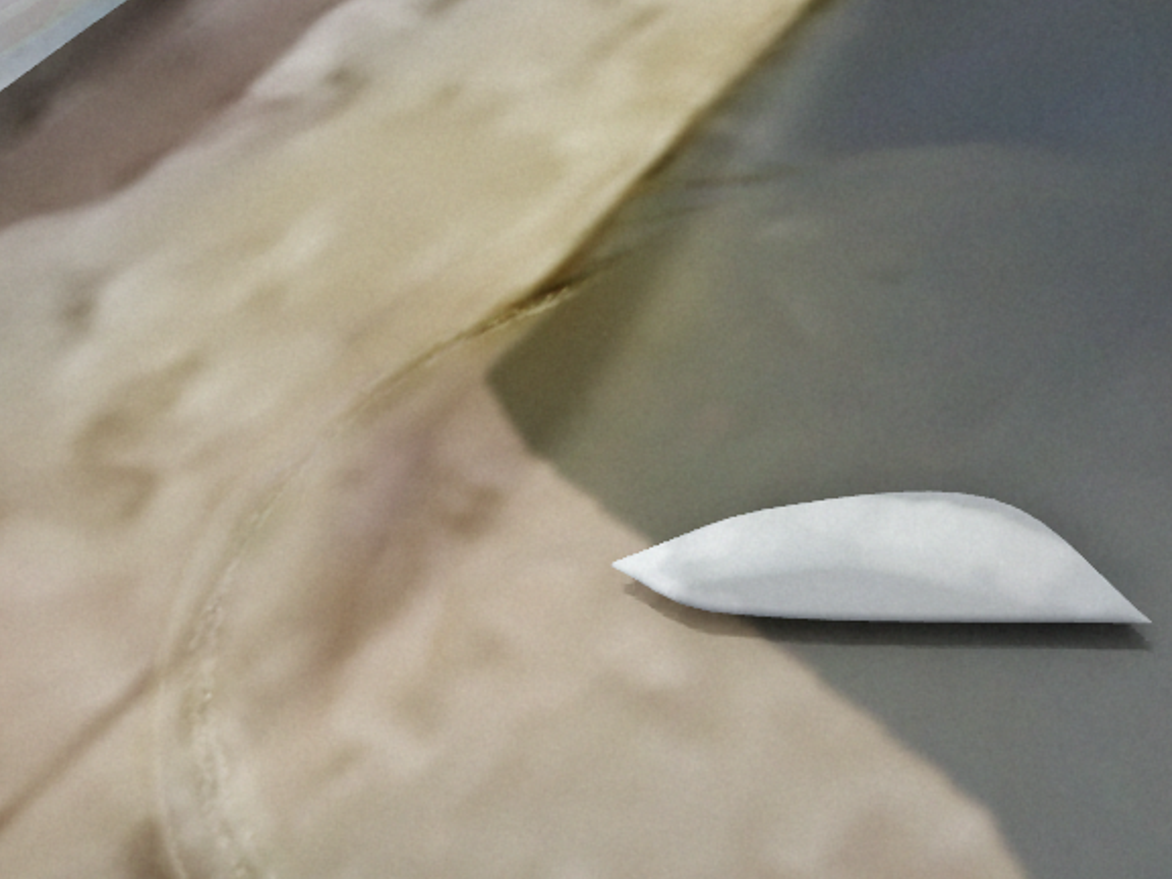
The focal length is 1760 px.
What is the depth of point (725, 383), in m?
0.178
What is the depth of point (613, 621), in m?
0.168
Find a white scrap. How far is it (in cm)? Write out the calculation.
Location: (957, 574)
Opposite edges: (634, 554), (1084, 558)
Size in the image = sqrt((1084 - 634)^2 + (558 - 554)^2) = 450 px
True size: about 4.3 cm
Depth = focal length * true size / size in the image = 1760 * 4.3 / 450 = 16.8 cm
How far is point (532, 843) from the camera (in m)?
0.158
